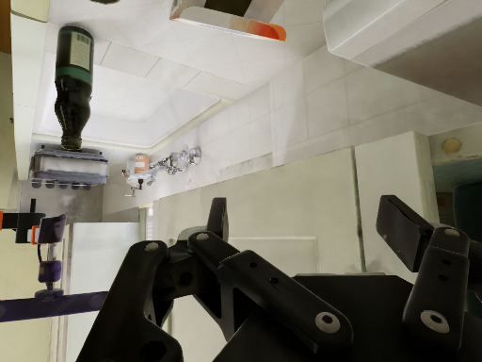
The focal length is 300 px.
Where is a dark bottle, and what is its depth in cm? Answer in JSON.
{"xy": [80, 91], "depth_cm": 57.7}
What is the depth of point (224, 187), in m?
0.383
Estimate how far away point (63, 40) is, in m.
0.577
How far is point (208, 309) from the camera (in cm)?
11.2
